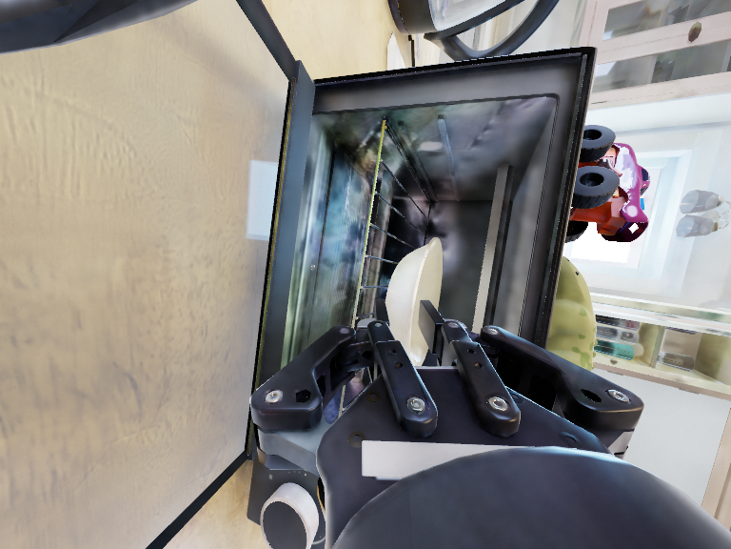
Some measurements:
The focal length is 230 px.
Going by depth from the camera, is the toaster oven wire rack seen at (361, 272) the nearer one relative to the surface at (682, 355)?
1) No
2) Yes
2) Yes

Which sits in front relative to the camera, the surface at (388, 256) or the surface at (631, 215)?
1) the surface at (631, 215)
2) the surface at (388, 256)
1) the surface at (631, 215)

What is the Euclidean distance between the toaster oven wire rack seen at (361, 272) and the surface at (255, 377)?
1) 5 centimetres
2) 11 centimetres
2) 11 centimetres

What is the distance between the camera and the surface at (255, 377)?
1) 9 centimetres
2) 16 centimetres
2) 16 centimetres

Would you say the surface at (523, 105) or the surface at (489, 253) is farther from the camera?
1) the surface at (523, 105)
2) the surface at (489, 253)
2) the surface at (489, 253)

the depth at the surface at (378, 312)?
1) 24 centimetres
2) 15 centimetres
2) 15 centimetres

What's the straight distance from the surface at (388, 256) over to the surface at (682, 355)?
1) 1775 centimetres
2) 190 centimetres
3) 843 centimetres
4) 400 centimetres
2) 190 centimetres

